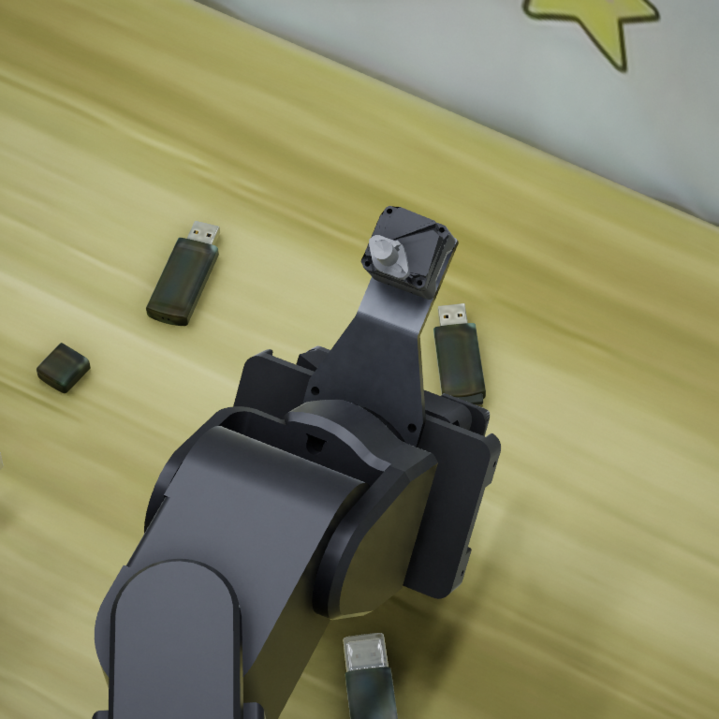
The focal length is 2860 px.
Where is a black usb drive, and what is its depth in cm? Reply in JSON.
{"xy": [462, 341], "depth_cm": 123.1}
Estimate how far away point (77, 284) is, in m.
1.27
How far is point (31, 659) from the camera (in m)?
1.16
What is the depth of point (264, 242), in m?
1.28
